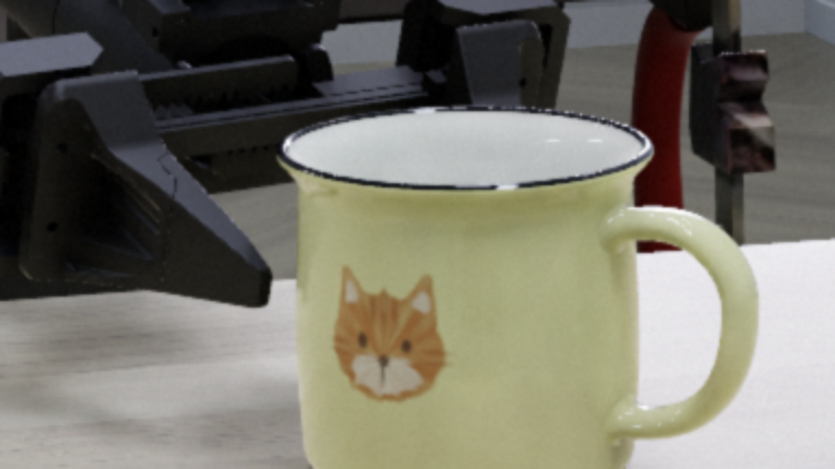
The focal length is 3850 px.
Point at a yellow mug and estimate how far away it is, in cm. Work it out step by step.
Pixel: (400, 280)
Opposite edges: (296, 287), (755, 287)
Apparent span = 755 − 296 = 459 px
Actual span ≈ 11.5 cm
Depth = focal length × actual span ÷ apparent span = 3850 × 11.5 ÷ 459 = 96.5 cm
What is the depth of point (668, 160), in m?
1.535
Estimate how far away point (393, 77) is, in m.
1.101
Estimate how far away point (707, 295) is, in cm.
116.6
